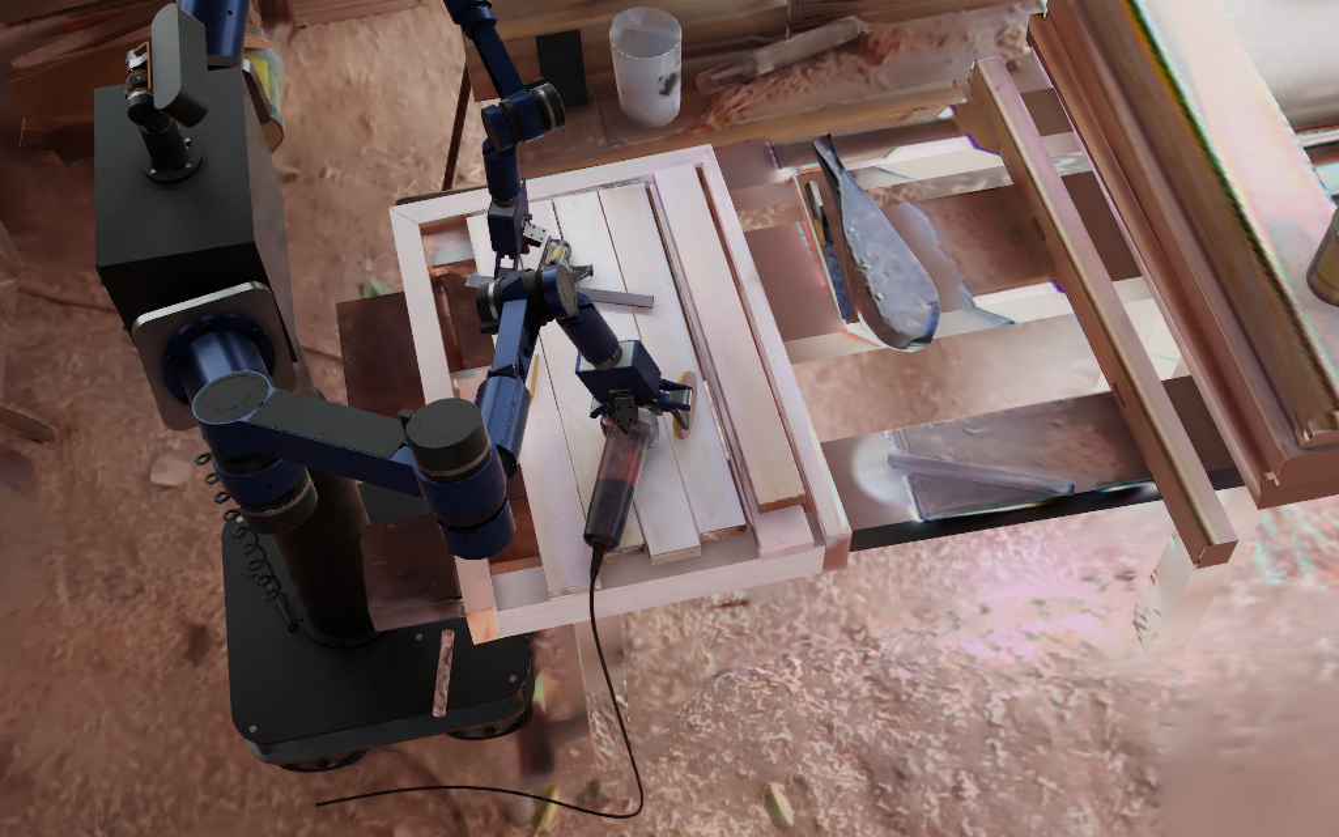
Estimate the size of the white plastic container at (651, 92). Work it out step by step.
Actual size ≈ 21.6 cm
Opposite edges: (644, 6), (644, 126)
Size in the image = 126 - 6 = 120 px
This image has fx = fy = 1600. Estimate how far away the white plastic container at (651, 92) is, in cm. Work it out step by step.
Distance from the camera = focal length · actual size / size in the image = 1600 · 21.6 / 120 = 288.0 cm
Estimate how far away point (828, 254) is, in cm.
267.1
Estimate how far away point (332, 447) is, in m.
1.590
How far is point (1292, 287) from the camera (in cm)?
240.9
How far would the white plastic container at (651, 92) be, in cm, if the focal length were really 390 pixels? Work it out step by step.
Distance from the camera = focal length · actual size / size in the image = 390 · 21.6 / 120 = 70.2 cm
